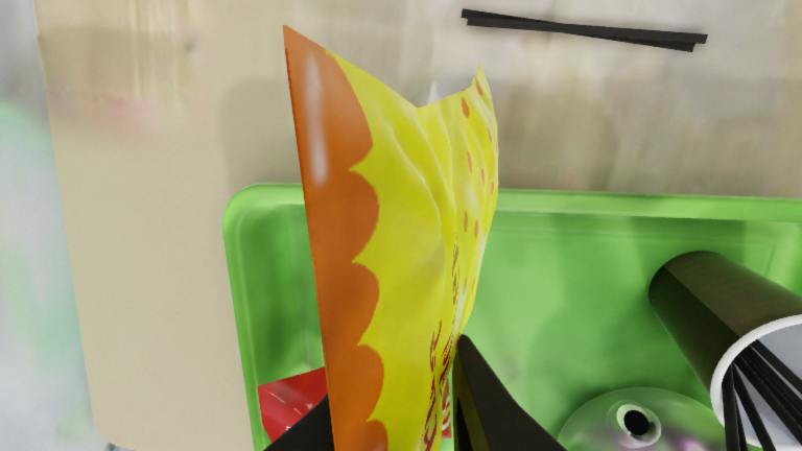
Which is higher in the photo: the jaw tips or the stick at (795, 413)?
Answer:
The jaw tips.
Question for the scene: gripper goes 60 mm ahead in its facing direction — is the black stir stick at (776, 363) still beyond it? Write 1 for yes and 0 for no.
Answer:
1
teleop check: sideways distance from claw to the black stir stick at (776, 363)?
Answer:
Right by 17.4 cm.
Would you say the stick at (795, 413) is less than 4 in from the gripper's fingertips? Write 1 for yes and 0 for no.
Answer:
0
